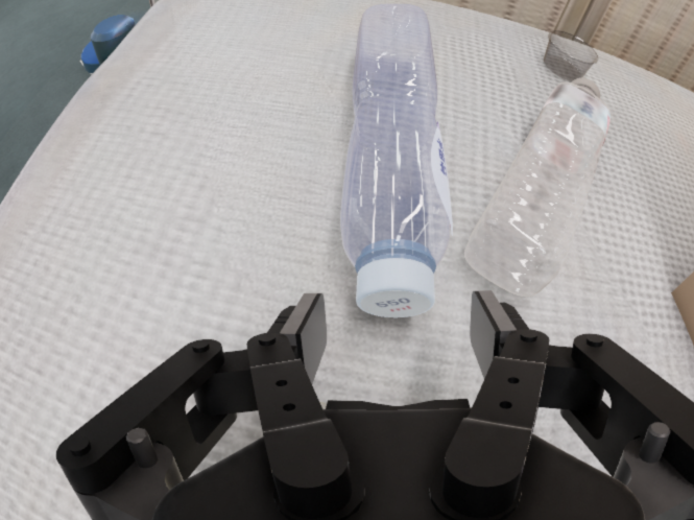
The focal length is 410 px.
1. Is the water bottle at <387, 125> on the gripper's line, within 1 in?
no
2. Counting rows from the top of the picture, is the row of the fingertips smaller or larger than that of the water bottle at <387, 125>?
The row number is larger for the fingertips.
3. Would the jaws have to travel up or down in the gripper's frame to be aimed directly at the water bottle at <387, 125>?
In the gripper's own frame, the vertical direction toward the water bottle at <387, 125> is up.
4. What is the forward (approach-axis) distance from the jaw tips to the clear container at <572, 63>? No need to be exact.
Approximately 9 in.
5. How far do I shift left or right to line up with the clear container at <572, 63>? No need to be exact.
It comes to 7 in to the right.
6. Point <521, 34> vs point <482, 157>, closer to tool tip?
Point <482, 157> is the nearer one.
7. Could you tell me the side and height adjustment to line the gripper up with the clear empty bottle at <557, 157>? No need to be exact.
Jog 4 in to the right and 2 in up.
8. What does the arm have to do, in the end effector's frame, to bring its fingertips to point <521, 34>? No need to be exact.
Measured from the fingertips in the gripper's own frame, point <521, 34> lies 5 in to the right, 7 in up and 12 in forward.
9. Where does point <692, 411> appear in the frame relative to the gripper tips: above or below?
In the frame, point <692, 411> is below the gripper tips.
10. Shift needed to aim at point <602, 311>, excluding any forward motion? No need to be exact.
About 5 in to the right and 1 in down.
